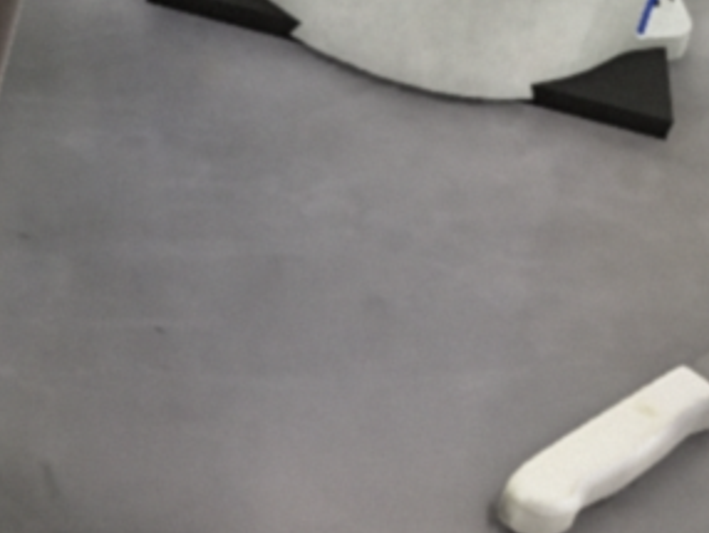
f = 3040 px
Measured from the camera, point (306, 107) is 923mm away.
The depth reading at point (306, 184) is 889mm.
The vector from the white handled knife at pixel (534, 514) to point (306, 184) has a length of 151mm.
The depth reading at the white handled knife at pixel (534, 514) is 782mm.
